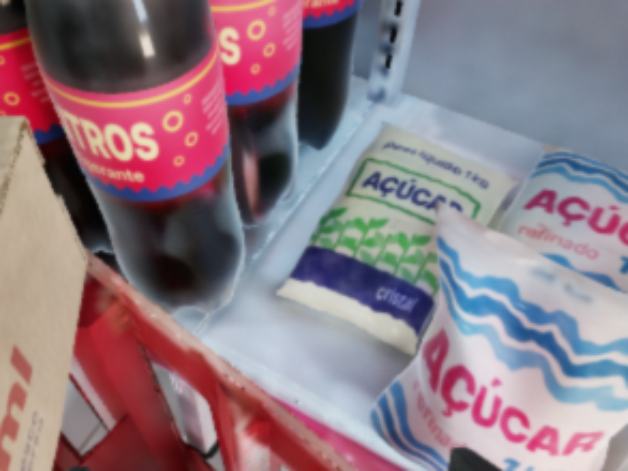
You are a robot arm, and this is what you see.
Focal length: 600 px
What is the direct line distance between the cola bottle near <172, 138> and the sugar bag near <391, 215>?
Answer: 0.220 m
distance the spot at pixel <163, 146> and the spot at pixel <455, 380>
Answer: 0.207 m
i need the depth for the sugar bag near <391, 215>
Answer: 0.497 m
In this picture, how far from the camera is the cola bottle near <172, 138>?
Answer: 0.331 m
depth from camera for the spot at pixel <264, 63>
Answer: 0.405 m
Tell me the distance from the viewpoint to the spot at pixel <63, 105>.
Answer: 0.317 m
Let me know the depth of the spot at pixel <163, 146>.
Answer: 0.332 m
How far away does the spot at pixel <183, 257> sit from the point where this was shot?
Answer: 0.405 m
